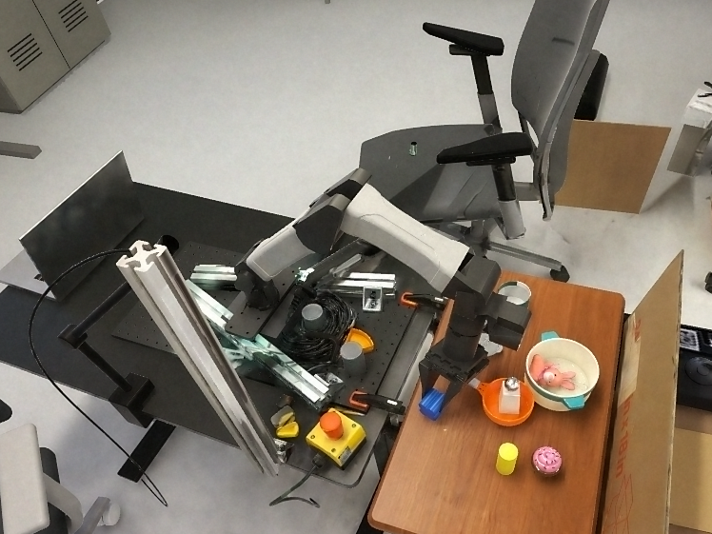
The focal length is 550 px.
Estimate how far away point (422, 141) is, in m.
1.906
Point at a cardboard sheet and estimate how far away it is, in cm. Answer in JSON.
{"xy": [665, 471], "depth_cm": 75.0}
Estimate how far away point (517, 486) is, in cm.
90.7
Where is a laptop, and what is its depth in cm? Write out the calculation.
Position in the image: (98, 213)
Edges: (15, 287), (133, 184)
Span in the image = √((133 − 15)² + (287 − 184)²) = 157 px
Actual span ≈ 36.5 cm
Depth = focal length × actual span / span in the image = 550 × 36.5 / 157 = 127.9 cm
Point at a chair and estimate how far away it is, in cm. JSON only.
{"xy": [456, 182], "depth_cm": 176.8}
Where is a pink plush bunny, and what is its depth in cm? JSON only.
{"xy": [538, 372], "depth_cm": 100.0}
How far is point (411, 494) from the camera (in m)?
0.908
